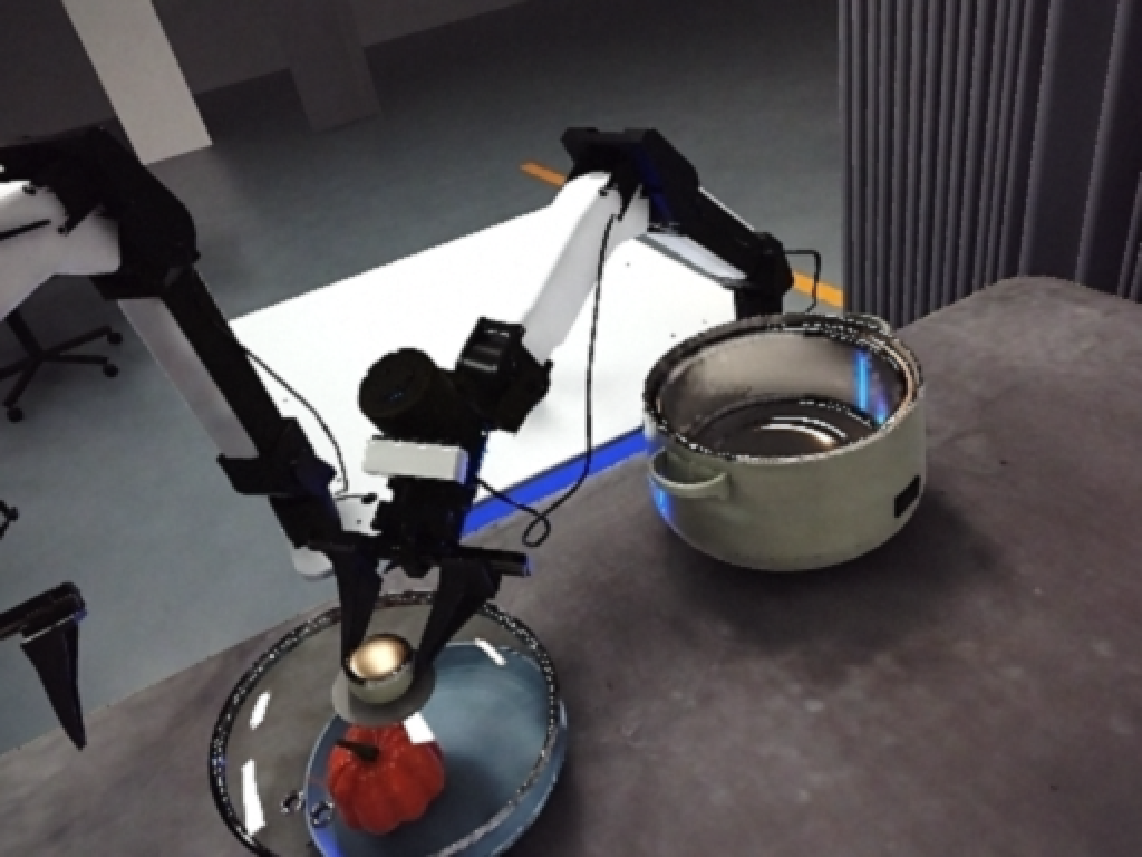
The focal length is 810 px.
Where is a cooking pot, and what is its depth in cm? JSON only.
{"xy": [815, 443], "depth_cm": 77.0}
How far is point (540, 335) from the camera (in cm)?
66.7
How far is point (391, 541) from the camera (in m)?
0.578
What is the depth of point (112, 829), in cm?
62.7
